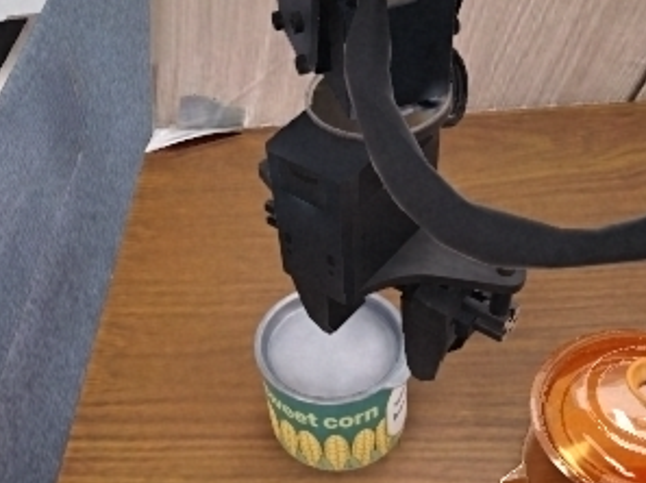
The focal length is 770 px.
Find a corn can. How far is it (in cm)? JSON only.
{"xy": [333, 442], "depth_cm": 33.4}
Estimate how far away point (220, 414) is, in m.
0.38
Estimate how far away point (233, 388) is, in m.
0.39
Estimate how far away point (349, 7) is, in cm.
18.5
